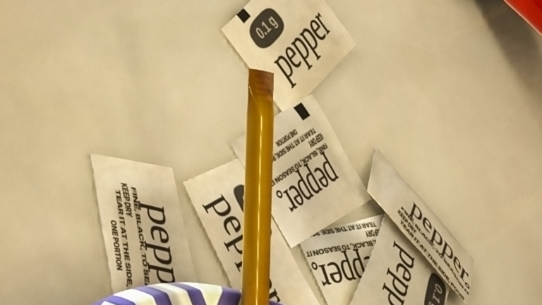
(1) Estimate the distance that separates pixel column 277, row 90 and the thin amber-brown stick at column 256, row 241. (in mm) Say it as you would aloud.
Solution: one hundred three millimetres
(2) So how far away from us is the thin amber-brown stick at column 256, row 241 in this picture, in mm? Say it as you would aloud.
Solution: six hundred twenty-five millimetres
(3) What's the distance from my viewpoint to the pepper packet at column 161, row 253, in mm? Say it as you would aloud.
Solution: six hundred seventy-two millimetres
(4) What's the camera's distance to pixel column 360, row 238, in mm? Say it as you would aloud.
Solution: seven hundred twenty-two millimetres
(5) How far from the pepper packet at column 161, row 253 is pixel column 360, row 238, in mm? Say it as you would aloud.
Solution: sixty-six millimetres
